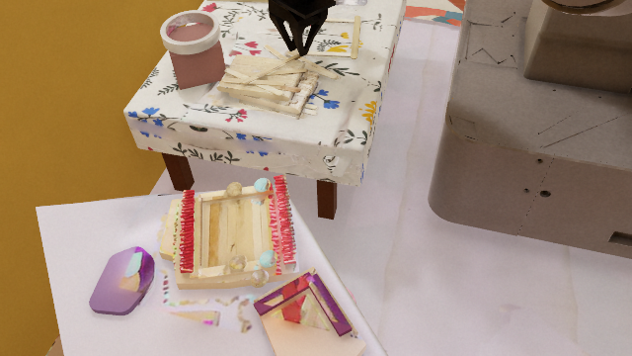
* **measured distance the flat purple slab at (123,269) to pixel (88,278):** 4.1 centimeters
* **depth to pixel (497,213):** 81.4 centimeters
* **sensor-to-flat craft decoration at (282,311) distance:** 51.7 centimeters
* **depth of the flat purple slab at (123,269):** 56.1 centimeters
* **depth reading for the white tape roll at (196,14):** 86.2 centimeters
* **the wooden stick at (254,78) camera range:** 82.7 centimeters
